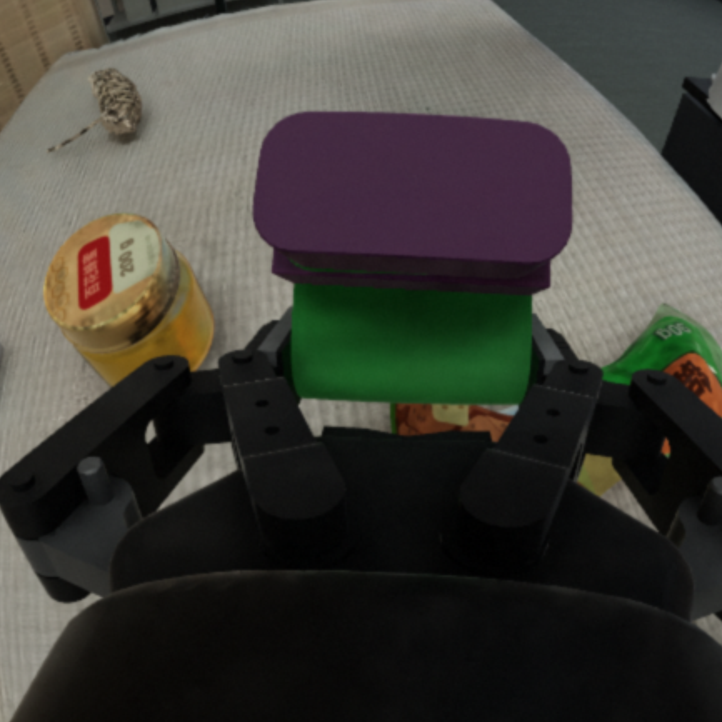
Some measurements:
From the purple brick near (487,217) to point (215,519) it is 67 millimeters.
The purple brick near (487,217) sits 83 millimeters from the camera.
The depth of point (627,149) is 354 millimeters.
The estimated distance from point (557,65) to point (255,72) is 344 millimeters.
